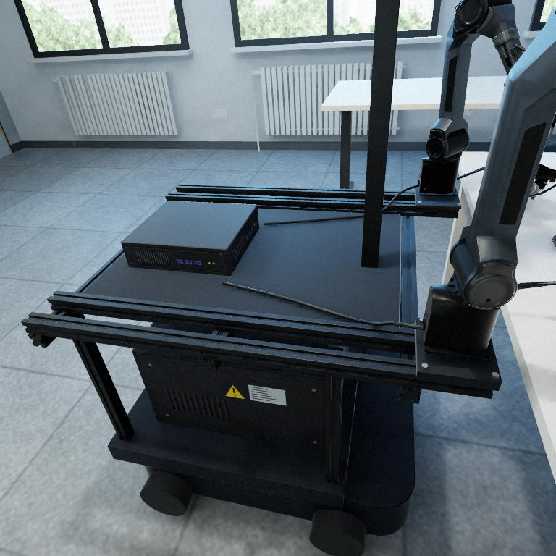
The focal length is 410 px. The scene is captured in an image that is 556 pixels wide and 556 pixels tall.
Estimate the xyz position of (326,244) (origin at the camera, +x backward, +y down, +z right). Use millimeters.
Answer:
(-995, -82, 119)

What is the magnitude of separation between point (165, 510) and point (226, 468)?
0.309 metres

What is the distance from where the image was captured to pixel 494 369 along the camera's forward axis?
584 millimetres

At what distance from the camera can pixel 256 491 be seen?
1089 millimetres

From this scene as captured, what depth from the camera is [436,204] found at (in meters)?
1.062

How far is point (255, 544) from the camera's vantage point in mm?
1113

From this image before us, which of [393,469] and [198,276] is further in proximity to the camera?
[393,469]

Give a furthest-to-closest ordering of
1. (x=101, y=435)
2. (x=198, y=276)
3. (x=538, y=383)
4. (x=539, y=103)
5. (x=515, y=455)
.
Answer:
(x=101, y=435) > (x=515, y=455) > (x=198, y=276) > (x=538, y=383) > (x=539, y=103)

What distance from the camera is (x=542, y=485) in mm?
1192

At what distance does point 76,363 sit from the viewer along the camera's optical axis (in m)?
1.739

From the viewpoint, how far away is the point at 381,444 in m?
1.120

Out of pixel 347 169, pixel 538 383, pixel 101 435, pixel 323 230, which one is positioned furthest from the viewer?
pixel 347 169

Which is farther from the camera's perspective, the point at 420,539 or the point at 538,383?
the point at 420,539

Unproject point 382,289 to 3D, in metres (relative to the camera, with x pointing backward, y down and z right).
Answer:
(-0.828, 0.024, 0.212)

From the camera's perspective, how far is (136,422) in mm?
1169

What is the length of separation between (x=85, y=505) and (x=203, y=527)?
0.380m

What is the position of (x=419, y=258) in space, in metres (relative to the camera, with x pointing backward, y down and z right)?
(-2.237, -0.109, 0.775)

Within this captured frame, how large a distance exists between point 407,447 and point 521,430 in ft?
1.659

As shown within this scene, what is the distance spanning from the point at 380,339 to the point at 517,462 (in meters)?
0.925

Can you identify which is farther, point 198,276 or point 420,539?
point 420,539

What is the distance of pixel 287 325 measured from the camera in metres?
0.722

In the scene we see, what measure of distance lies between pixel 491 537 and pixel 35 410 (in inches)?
61.67

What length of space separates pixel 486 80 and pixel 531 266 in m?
2.161
